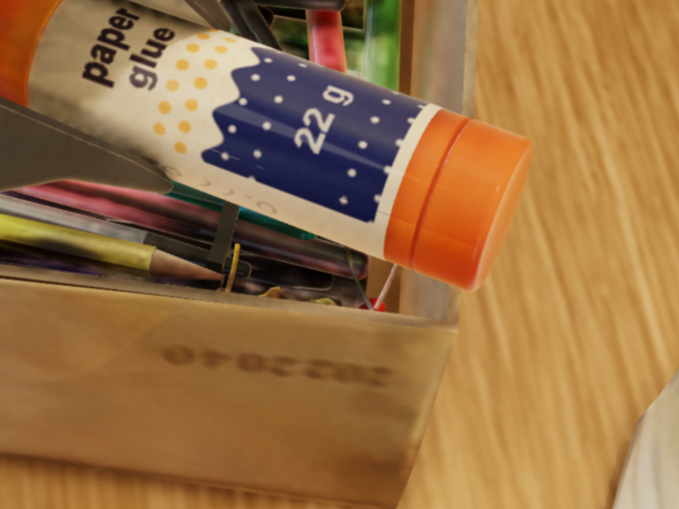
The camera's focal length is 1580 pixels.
The nearer to the camera, of pixel column 74, row 166 and pixel column 87, row 328, is pixel column 74, row 166.
In this photo, of pixel column 146, row 412 and the glue stick located at column 373, row 164, the more distant one is pixel column 146, row 412.
Along the camera's viewing axis, pixel column 490, row 273 is 45.2 cm out.
Pixel column 56, row 344 sits 34.4 cm from the camera.
The camera sees pixel column 317, row 363 at a depth of 34.2 cm.
The range from the camera to pixel column 296, row 39 is 43.8 cm.
